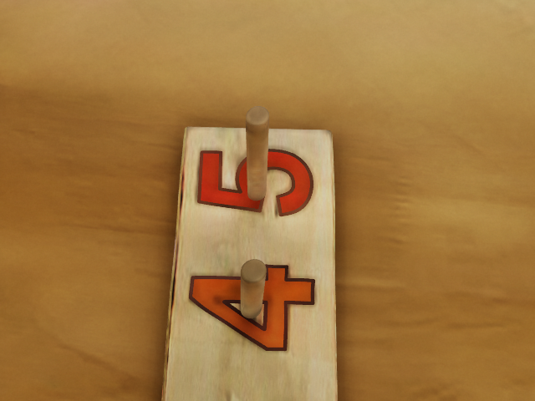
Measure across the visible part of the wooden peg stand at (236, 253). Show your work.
Actual span ≈ 5.5 cm
Edge pixels: (173, 253), (335, 253)
Span in the image = 335 − 173 = 162 px
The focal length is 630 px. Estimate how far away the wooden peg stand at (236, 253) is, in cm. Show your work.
Distance = focal length × actual span ÷ span in the image = 630 × 5.5 ÷ 162 = 21.4 cm
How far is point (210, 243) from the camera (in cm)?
21.2
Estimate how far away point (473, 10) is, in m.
0.266
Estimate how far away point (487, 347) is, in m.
0.211
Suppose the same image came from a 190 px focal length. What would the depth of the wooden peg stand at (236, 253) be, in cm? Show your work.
Distance = focal length × actual span ÷ span in the image = 190 × 5.5 ÷ 162 = 6.5 cm
